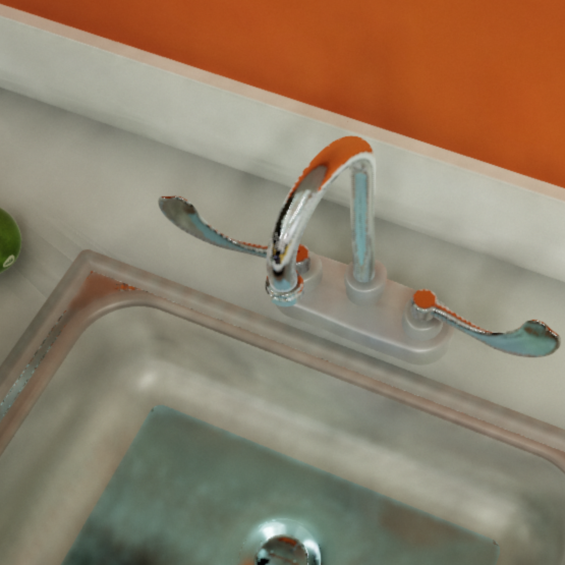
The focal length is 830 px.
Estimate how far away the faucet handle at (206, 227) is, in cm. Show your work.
Actual size ~ 8.3 cm
Edge pixels: (158, 200), (256, 256)
Size in pixels = sqrt((256 - 158)**2 + (256 - 200)**2) = 113 px
Depth = focal length * actual size / size in pixels = 830 * 8.3 / 113 = 61.0 cm
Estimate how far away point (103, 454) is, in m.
0.72
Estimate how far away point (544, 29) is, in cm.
49.7
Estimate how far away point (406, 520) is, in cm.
70.0
